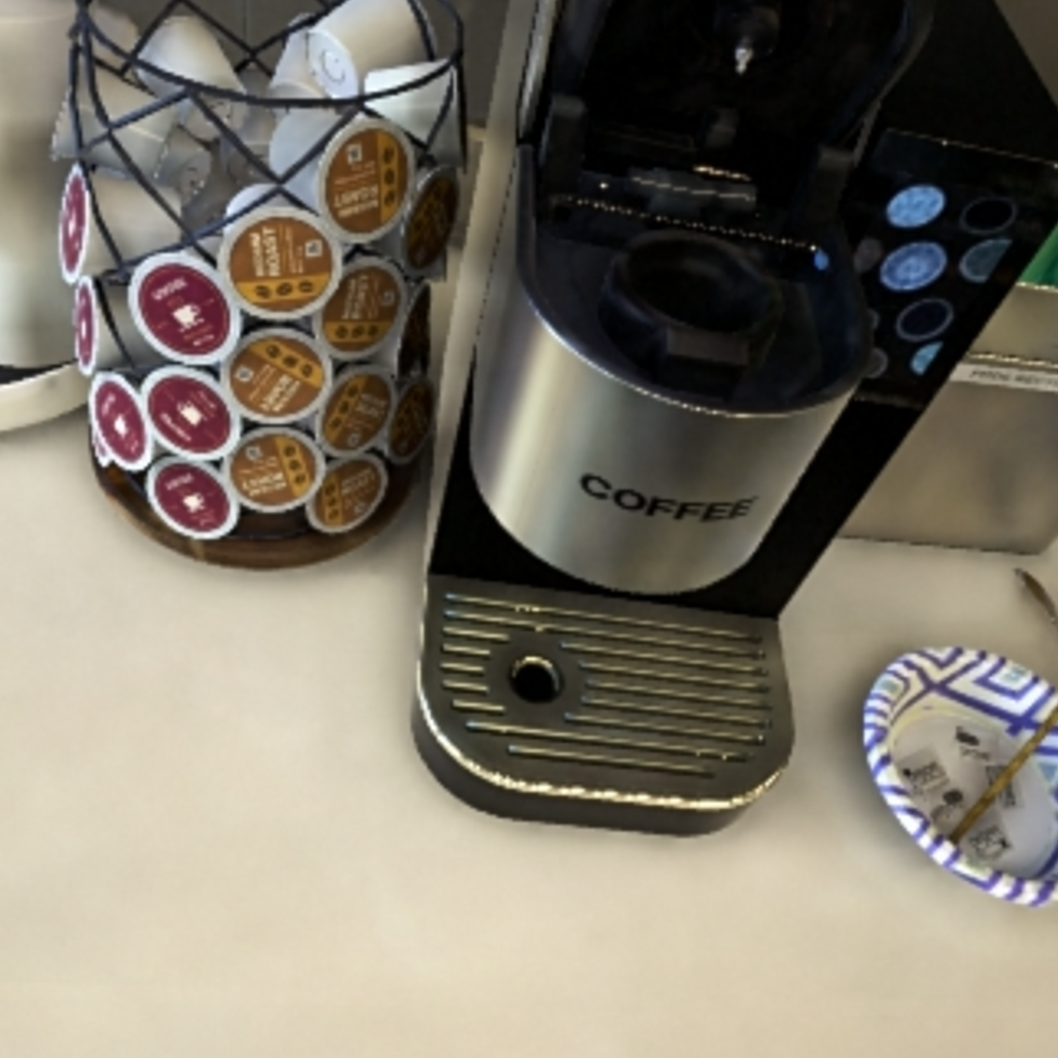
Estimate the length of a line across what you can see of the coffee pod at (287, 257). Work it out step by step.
Real size ≈ 5.1 cm
Edge pixels: (227, 294), (331, 231)
Size in pixels = sqrt((331 - 227)^2 + (294 - 231)^2) = 122 px
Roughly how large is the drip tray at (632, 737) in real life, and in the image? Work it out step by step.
Real size ≈ 20.1 cm
Edge pixels: (411, 686), (794, 738)
Size in pixels = sqrt((794 - 411)^2 + (738 - 686)^2) = 387 px
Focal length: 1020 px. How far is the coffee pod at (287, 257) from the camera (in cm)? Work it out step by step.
Distance from the camera = focal length * real size / size in pixels = 1020 * 5.1 / 122 = 42.6 cm
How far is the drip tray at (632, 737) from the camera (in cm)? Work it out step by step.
Distance from the camera = focal length * real size / size in pixels = 1020 * 20.1 / 387 = 53.0 cm
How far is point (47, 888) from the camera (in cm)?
45.7
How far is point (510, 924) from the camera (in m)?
0.488
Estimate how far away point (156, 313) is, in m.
0.444
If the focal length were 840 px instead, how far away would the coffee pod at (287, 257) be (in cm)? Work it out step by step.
Distance from the camera = focal length * real size / size in pixels = 840 * 5.1 / 122 = 35.1 cm
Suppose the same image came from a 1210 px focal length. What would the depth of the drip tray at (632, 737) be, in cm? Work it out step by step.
Distance from the camera = focal length * real size / size in pixels = 1210 * 20.1 / 387 = 62.8 cm
